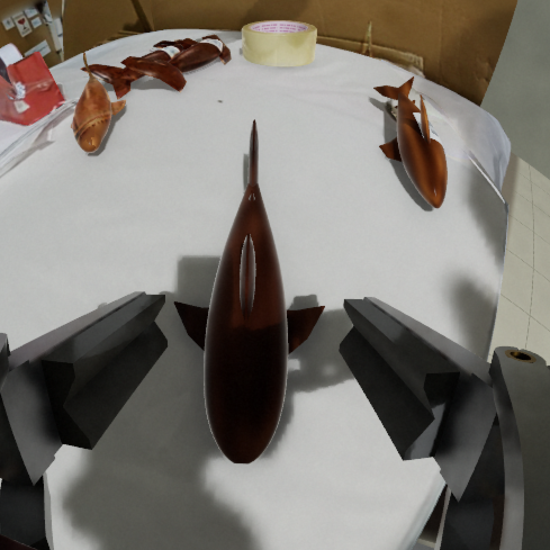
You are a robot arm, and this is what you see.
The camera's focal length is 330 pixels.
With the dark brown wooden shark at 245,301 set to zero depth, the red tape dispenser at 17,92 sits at 16.6 centimeters.
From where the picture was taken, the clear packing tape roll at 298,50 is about 36.7 centimeters away.
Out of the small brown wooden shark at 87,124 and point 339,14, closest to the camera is the small brown wooden shark at 87,124.
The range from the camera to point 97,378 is 6.3 centimeters.
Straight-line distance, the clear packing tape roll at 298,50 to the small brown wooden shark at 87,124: 28.7 centimeters.
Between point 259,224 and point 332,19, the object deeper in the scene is point 332,19.
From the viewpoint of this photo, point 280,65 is 38.1 centimeters away.
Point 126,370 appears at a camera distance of 7.6 centimeters.
